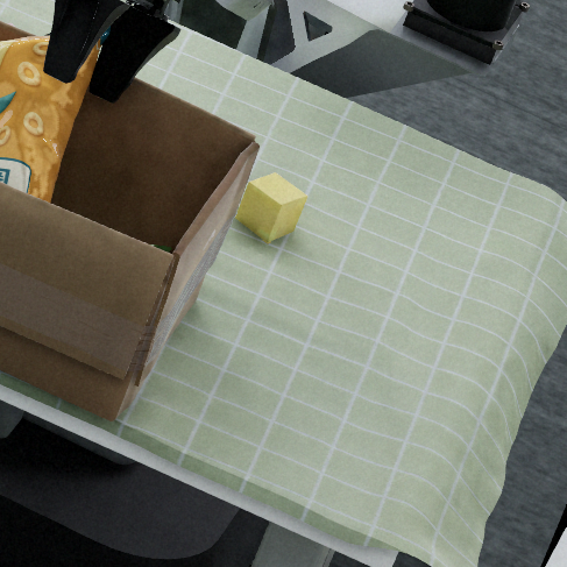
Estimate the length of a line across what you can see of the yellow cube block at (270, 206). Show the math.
Real span ≈ 4.7 cm
Endpoints: (253, 231), (288, 182)
Span in pixels = √((288 - 253)² + (231 - 182)²) = 60 px
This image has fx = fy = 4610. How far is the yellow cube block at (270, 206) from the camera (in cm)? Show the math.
Depth = focal length · real span / span in pixels = 4610 · 4.7 / 60 = 361.1 cm
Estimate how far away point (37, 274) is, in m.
3.23
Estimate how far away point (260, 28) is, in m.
3.98
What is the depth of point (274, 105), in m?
3.73
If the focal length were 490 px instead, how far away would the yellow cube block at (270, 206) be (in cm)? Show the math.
Depth = focal length · real span / span in pixels = 490 · 4.7 / 60 = 38.4 cm
